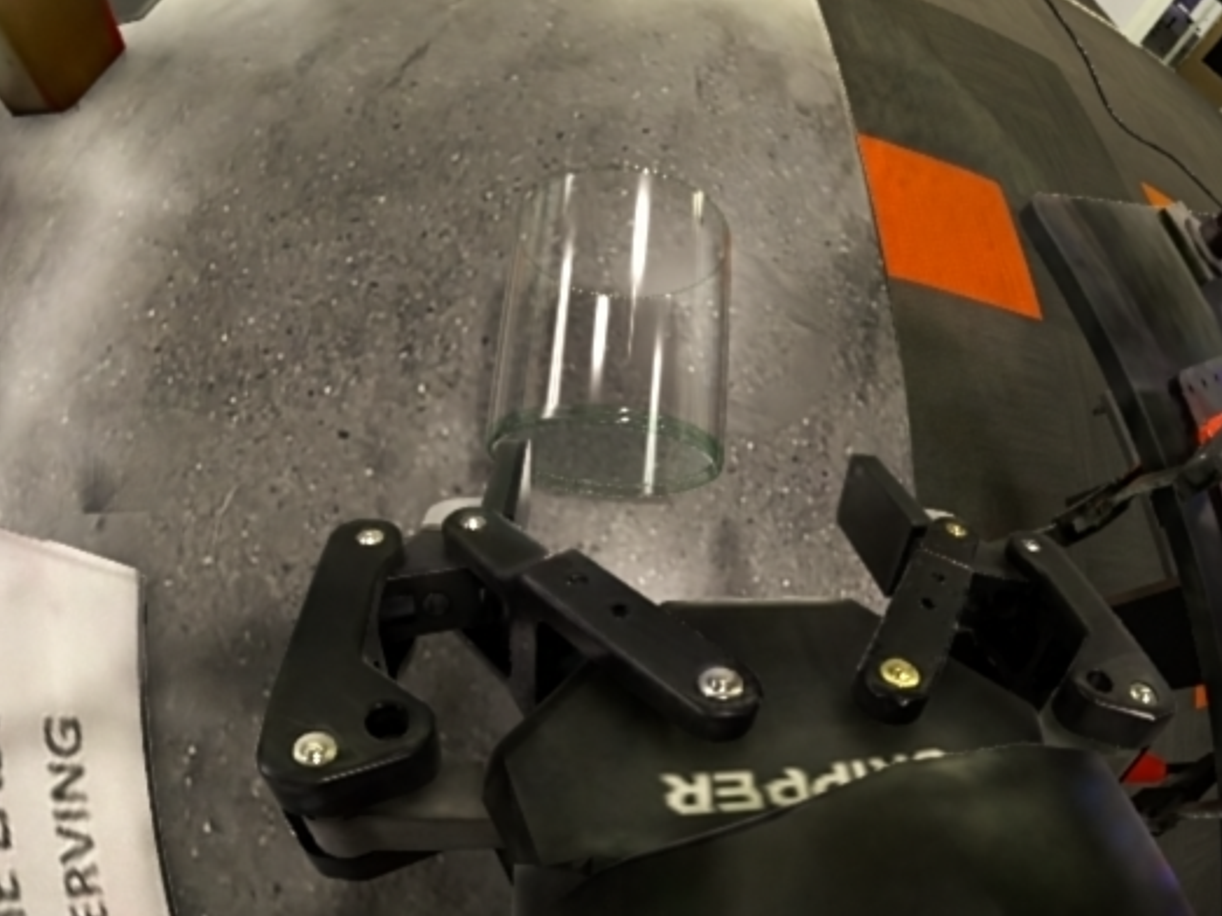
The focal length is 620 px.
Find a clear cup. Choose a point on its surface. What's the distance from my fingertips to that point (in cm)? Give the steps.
Where the fingertips would meet: at (685, 456), depth: about 17.1 cm
Clear cup: at (646, 258), depth: about 17.5 cm
Ahead = object depth - fingertip depth = 17.5 - 17.1 = 0.4 cm
Right of the fingertips: about -1.0 cm
Down from the fingertips: about -5.8 cm
Distance = sqrt(ahead^2 + right^2 + down^2) = sqrt(0.4^2 + (-1.0)^2 + (-5.8)^2) = 5.9 cm
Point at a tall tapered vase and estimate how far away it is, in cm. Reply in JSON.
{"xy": [59, 19], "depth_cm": 22.9}
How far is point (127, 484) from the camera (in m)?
0.212
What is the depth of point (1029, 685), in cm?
10.0
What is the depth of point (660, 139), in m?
0.301
